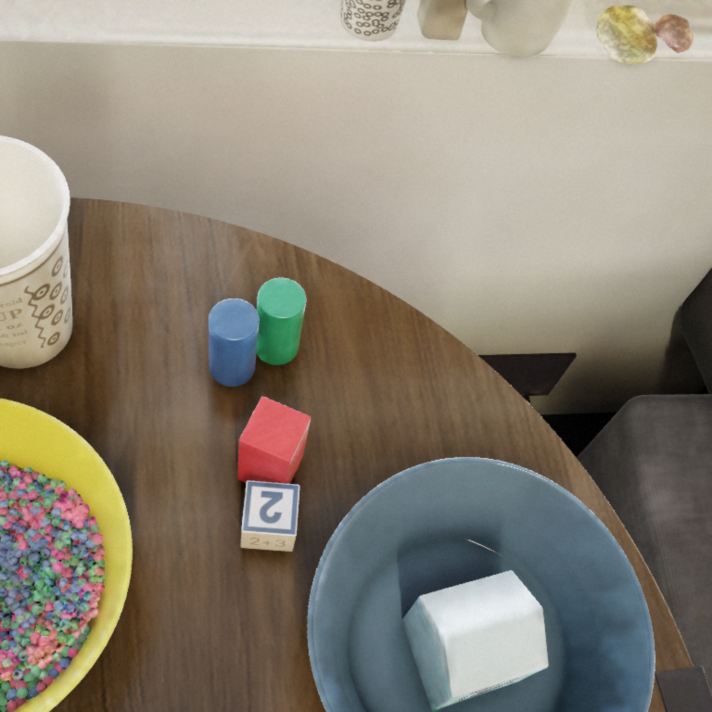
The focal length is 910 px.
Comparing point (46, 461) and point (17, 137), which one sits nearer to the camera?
point (46, 461)

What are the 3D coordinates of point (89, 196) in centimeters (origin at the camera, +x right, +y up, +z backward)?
(-33.6, 20.2, -114.5)

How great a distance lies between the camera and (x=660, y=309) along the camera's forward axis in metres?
1.56

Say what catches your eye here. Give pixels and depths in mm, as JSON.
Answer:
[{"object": "number block", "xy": [273, 511], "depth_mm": 497}, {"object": "house shaped box", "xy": [453, 666], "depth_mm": 434}, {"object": "yellow bowl", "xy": [55, 448], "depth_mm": 477}, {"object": "small colourful granules", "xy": [49, 490], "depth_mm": 486}]

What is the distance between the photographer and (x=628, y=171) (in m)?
1.21

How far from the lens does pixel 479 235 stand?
1.30 meters

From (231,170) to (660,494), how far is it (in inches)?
29.07

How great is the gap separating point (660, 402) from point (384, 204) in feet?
1.68

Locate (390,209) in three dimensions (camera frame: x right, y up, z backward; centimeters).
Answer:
(4.7, 19.9, -122.9)

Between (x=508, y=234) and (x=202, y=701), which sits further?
(x=508, y=234)

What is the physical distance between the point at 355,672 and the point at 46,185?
31.2cm

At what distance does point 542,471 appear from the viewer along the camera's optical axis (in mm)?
562

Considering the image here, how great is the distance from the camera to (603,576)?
0.48 meters

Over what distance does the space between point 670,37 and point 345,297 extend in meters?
0.64

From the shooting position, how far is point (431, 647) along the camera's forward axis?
0.46 meters

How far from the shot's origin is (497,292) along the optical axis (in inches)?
57.24

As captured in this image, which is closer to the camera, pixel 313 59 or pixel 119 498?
pixel 119 498

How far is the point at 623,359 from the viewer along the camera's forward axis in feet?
5.64
